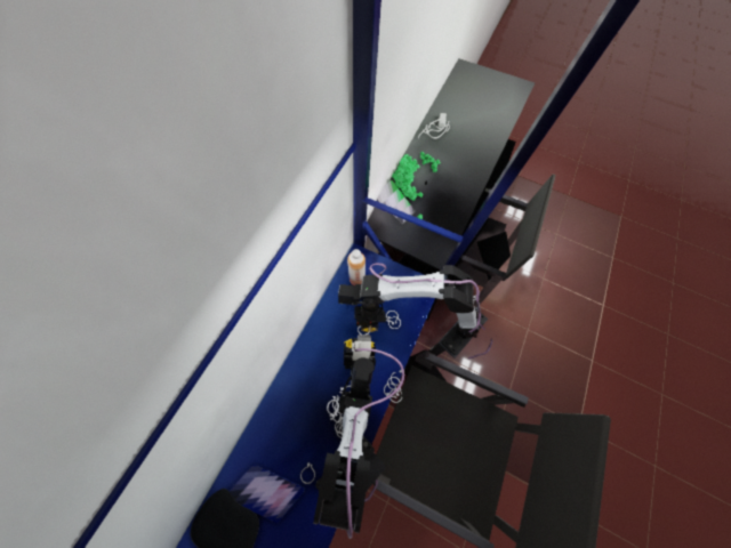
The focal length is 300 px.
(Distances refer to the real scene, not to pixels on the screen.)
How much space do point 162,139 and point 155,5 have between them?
0.112 metres

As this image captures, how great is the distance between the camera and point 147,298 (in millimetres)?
385

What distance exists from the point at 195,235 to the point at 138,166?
0.417 feet

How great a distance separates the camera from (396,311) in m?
1.163

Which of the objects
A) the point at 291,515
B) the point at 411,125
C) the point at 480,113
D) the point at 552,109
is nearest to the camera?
the point at 552,109

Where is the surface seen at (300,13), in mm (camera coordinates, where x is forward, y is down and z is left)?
(425, -372, 92)

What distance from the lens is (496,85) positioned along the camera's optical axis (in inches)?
68.41

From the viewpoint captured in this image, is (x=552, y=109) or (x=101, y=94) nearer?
(x=101, y=94)

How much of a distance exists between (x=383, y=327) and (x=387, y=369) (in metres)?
0.155

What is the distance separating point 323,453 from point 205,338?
2.098 feet

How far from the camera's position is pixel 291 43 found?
1.425 feet

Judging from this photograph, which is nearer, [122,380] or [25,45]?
[25,45]

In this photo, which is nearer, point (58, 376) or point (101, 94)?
point (101, 94)

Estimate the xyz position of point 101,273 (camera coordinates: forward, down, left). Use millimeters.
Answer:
(314, -1, 278)

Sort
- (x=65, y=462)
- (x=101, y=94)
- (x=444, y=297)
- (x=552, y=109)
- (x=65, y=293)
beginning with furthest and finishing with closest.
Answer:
1. (x=444, y=297)
2. (x=552, y=109)
3. (x=65, y=462)
4. (x=65, y=293)
5. (x=101, y=94)

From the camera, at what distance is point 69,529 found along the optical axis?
0.428m

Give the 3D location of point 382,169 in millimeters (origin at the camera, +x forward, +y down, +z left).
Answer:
(1231, -431, -68)

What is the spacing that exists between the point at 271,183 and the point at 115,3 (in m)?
0.305

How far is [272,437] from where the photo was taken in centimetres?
97.3

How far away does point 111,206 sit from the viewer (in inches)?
11.61

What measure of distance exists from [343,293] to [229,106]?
0.597 m

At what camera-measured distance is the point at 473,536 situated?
3.167 feet

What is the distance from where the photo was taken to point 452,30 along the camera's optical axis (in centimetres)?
136.5
